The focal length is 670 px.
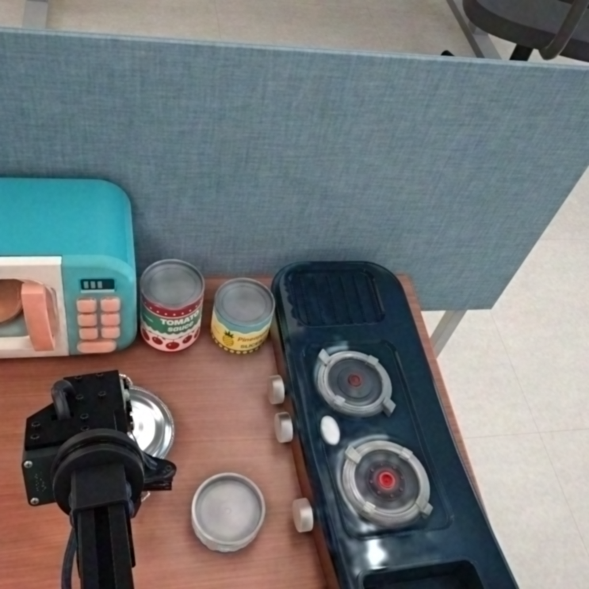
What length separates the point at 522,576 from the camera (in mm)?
1343

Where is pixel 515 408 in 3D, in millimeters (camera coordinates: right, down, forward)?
(523, 269, 1588)

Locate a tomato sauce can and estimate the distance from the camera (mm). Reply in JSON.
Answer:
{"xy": [172, 301], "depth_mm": 673}

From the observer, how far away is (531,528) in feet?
4.621

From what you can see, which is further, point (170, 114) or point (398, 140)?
point (398, 140)

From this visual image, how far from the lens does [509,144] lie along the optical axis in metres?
0.718

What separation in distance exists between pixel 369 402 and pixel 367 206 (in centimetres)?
22.5

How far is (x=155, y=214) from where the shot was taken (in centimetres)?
71.9

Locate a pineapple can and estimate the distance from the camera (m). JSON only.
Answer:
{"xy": [247, 310], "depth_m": 0.715}

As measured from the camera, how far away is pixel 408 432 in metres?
0.671

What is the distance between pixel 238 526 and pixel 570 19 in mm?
1531

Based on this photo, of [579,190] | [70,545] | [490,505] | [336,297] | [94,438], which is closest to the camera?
[94,438]

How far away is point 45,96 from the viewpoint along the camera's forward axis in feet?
1.916

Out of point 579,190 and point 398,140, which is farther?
point 579,190

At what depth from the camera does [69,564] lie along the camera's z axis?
0.347m

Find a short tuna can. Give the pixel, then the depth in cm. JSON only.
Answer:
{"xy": [229, 503], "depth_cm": 61.5}

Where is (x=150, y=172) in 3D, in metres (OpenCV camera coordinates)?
(-0.144, -0.122, 0.672)

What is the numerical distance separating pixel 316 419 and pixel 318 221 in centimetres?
23.3

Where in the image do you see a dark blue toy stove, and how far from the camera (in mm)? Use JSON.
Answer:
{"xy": [336, 315], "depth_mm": 743}

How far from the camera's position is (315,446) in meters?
0.640

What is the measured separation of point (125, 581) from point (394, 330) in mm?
517
